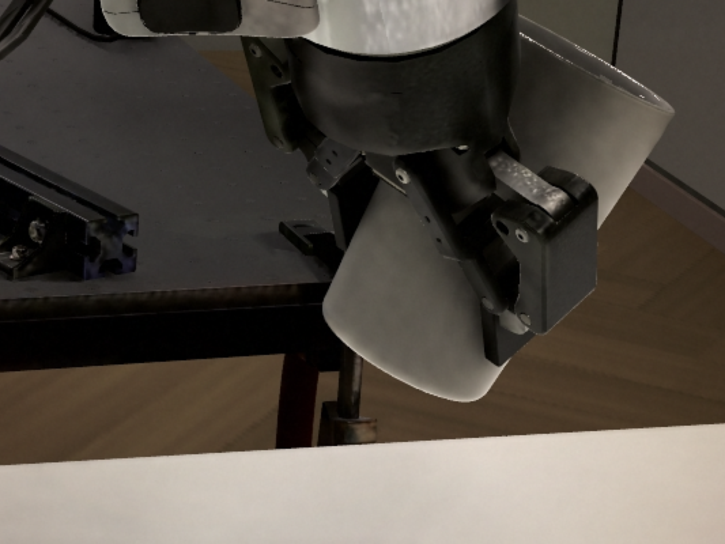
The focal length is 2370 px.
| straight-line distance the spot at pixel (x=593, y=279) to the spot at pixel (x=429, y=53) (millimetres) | 119 |
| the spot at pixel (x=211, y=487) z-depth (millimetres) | 1005 |
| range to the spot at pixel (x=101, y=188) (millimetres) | 1274 |
